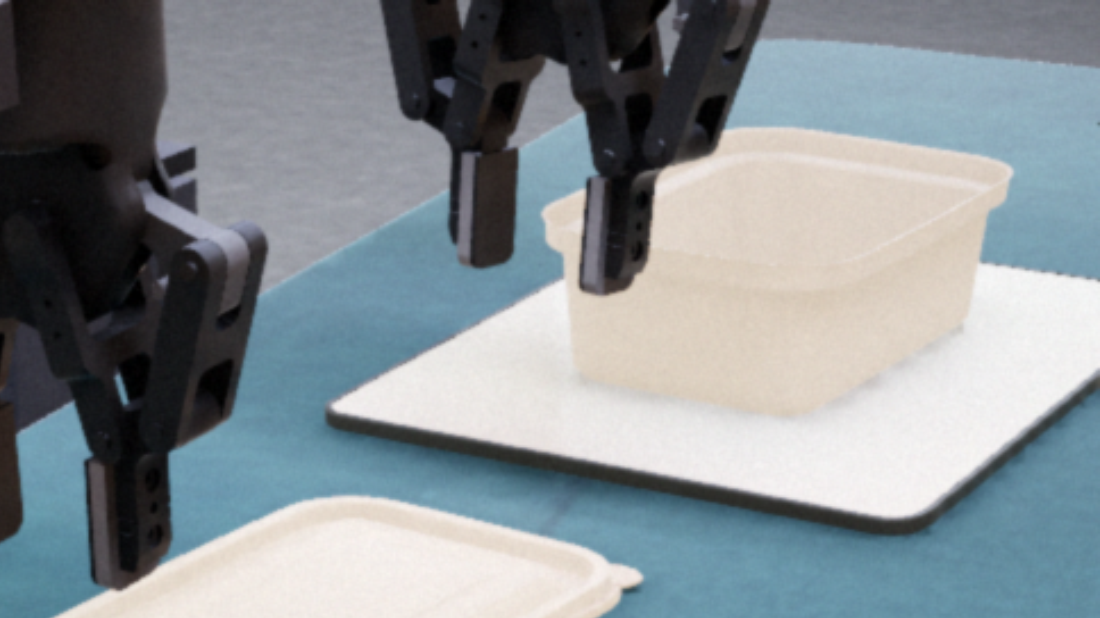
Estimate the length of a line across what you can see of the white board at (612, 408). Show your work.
True size ≈ 27.1 cm
Edge pixels: (325, 418), (1090, 393)
Size in the image = √((1090 - 325)² + (418 - 393)²) = 765 px
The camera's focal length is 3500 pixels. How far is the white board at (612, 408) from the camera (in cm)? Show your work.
Depth = focal length · true size / size in the image = 3500 · 27.1 / 765 = 124.0 cm
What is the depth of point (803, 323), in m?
1.199
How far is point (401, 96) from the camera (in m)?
1.126
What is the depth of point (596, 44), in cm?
106.7
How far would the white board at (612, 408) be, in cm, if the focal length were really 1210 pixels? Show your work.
Depth = focal length · true size / size in the image = 1210 · 27.1 / 765 = 42.9 cm
